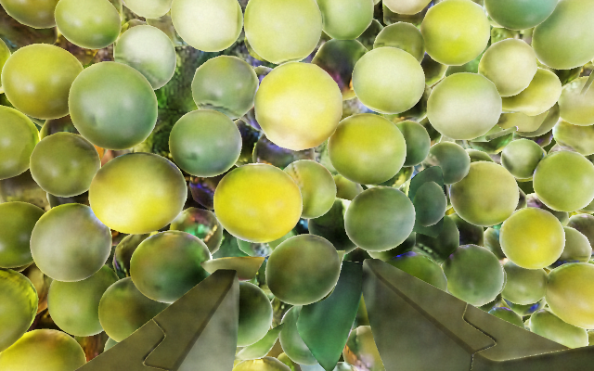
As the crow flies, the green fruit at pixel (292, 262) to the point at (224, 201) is 24 mm.
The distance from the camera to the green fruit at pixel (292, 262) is 105 mm.
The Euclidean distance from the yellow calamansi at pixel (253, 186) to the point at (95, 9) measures 69 mm.
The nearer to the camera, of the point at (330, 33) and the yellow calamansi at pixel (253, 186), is the yellow calamansi at pixel (253, 186).
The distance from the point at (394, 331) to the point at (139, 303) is 67 mm.
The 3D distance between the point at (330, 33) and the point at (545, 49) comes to 70 mm.
